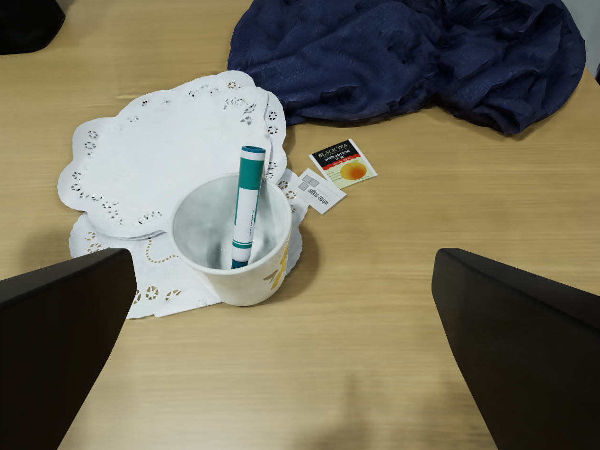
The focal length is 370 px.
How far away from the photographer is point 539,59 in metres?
0.45

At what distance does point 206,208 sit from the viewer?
1.056 feet

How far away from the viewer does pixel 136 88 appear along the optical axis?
520mm

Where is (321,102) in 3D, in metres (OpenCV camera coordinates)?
(0.026, -0.153, 0.459)

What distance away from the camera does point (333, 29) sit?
468 mm

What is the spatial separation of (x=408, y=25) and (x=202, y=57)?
302 millimetres

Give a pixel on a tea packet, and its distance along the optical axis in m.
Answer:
(343, 163), 0.427 m

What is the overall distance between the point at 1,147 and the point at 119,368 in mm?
346

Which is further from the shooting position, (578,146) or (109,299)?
(578,146)

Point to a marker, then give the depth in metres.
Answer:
(247, 219), 0.299 metres

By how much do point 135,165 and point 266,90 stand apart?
0.600ft

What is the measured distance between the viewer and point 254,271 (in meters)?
0.27

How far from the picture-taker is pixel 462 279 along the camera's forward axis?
0.06 meters

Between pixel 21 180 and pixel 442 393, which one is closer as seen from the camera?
pixel 442 393

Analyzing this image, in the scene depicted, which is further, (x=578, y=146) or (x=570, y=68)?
(x=570, y=68)

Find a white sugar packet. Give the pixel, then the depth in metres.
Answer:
(309, 190), 0.403 metres

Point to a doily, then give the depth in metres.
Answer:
(216, 140), 0.448 metres

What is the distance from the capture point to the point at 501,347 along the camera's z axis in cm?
5.4

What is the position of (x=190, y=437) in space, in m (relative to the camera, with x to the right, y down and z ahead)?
(-0.083, 0.161, 0.279)

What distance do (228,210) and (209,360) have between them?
0.13m

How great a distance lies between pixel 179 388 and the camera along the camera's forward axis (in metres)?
0.30
